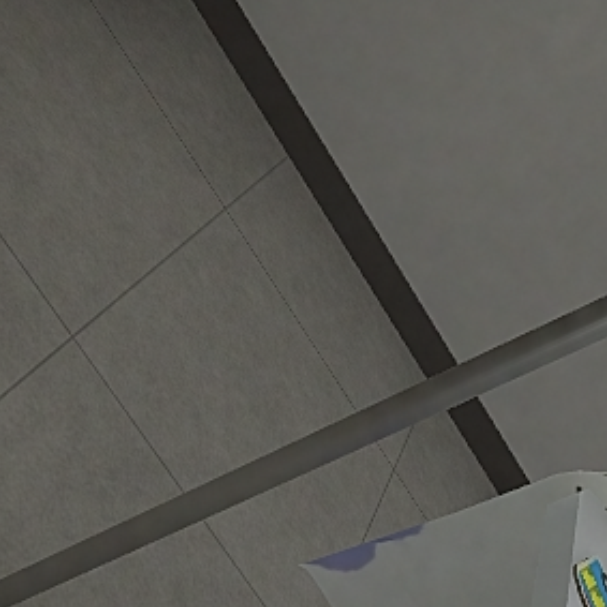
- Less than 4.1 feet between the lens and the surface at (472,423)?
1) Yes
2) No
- 2)
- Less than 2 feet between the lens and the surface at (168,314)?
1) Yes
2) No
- 2)
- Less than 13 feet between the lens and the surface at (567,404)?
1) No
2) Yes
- 2)
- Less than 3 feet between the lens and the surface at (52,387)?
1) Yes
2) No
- 2)
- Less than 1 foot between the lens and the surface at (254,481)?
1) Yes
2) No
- 2)
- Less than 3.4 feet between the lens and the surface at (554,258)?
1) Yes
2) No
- 2)
